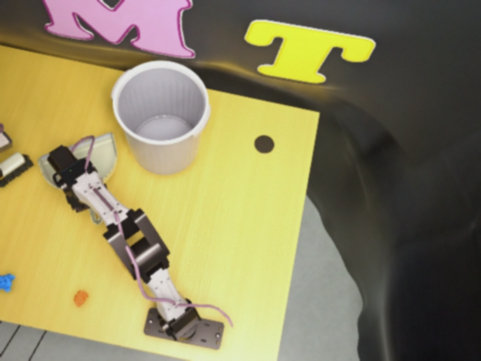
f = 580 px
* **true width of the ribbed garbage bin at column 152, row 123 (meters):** 0.23
